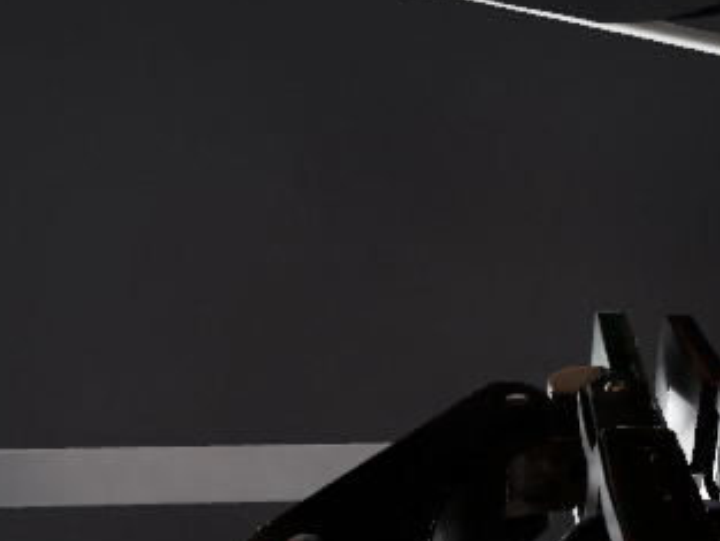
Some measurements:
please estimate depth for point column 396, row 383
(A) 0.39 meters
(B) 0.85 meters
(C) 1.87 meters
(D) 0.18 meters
C

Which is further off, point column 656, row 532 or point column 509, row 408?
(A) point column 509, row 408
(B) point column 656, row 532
A

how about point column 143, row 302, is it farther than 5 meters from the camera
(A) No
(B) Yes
A

